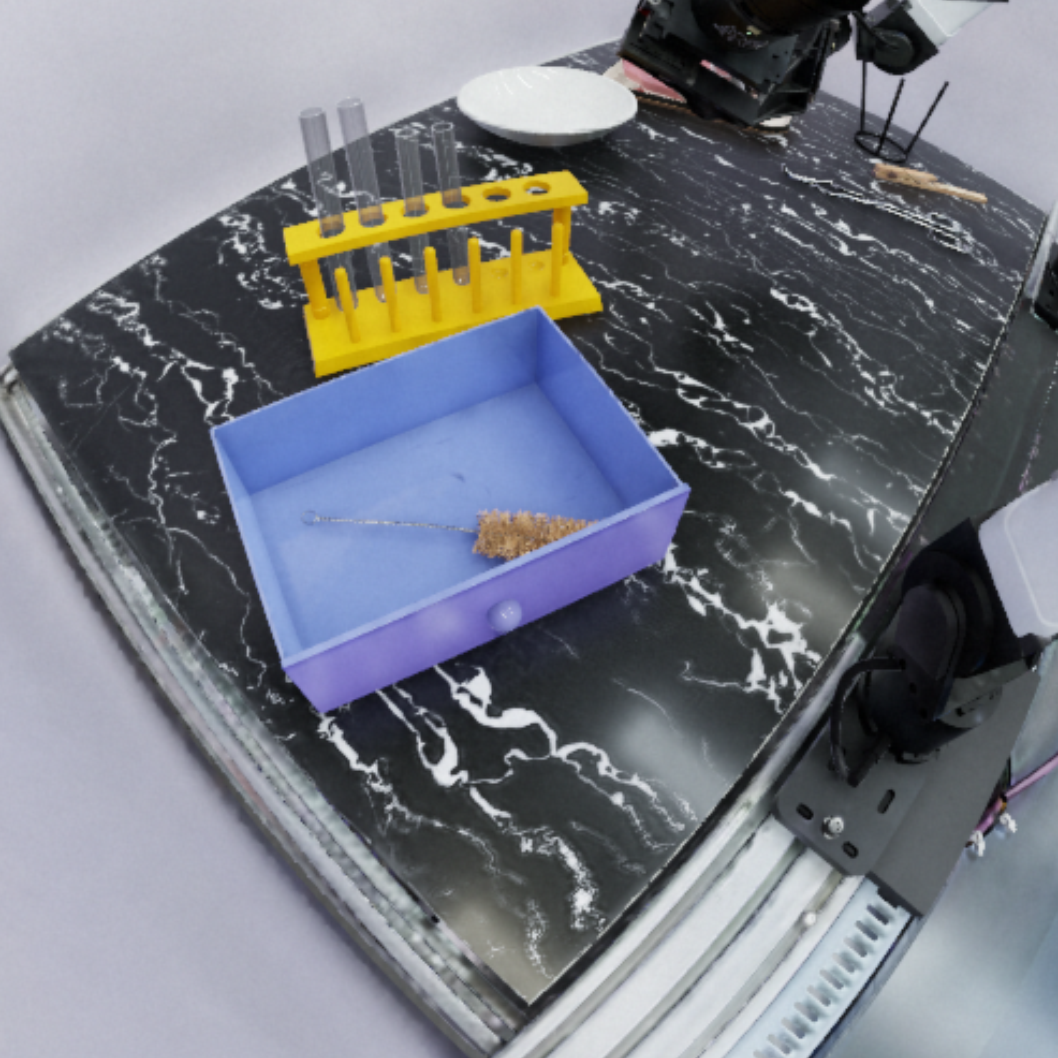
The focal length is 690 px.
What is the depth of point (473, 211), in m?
0.464
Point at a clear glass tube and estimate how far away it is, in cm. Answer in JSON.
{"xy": [320, 172], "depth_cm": 41.6}
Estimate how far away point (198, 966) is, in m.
0.182
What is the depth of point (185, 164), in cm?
64.0
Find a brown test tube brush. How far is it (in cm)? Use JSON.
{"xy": [522, 531], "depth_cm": 40.6}
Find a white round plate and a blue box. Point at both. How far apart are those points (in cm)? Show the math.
White round plate: at (537, 97), depth ≈ 73.6 cm
Blue box: at (413, 464), depth ≈ 45.9 cm
Gap across the image ≈ 51.6 cm
Depth gap = 73.6 - 45.9 = 27.7 cm
Distance = sqrt(gap across the image^2 + depth gap^2) = sqrt(51.6^2 + 27.7^2) = 58.6 cm
